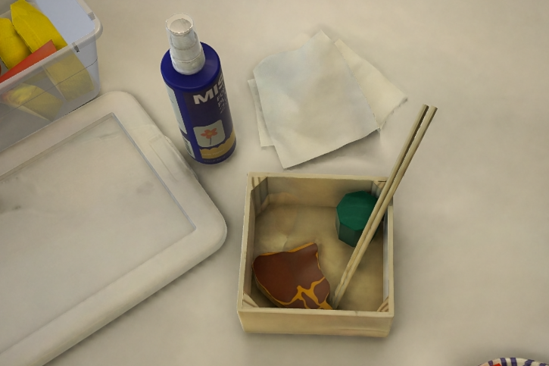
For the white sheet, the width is 13.7 cm.
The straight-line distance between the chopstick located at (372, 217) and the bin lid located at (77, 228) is 28.0 cm.
